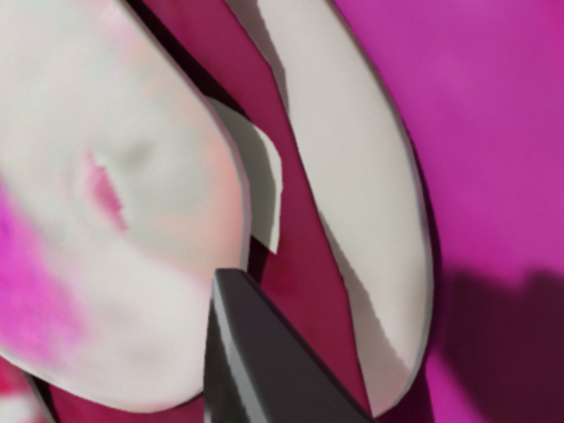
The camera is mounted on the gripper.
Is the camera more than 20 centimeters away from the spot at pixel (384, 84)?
no
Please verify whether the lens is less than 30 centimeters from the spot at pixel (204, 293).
yes
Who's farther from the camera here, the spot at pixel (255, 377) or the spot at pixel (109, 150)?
the spot at pixel (109, 150)
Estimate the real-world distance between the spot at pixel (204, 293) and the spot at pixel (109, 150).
2.2 centimeters
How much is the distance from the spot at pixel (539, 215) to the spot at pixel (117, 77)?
4.9 centimeters
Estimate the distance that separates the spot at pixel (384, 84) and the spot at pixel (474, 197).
1.6 centimeters
